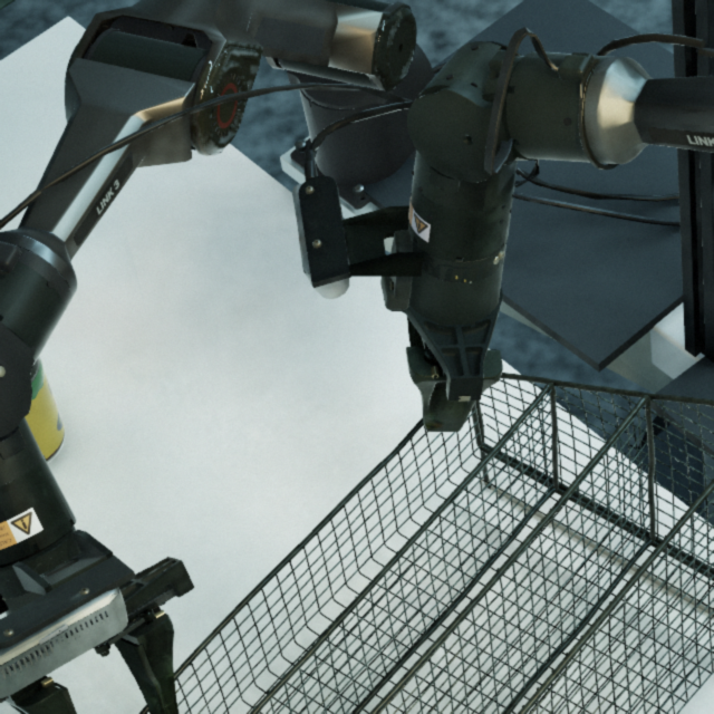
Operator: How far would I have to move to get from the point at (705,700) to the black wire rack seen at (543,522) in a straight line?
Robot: Around 0.21 meters.
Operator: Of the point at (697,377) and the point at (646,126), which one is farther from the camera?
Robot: The point at (697,377).
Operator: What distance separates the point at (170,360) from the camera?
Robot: Around 1.77 meters.
